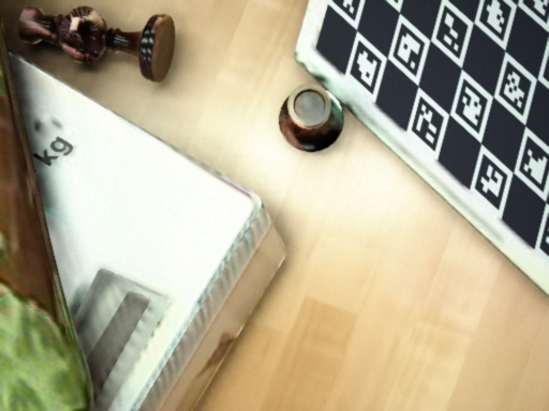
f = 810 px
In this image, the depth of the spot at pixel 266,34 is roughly fifteen inches.
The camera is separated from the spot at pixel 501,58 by fifteen inches.
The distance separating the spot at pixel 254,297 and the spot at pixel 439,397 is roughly four inches.
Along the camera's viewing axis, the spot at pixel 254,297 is fifteen inches out.
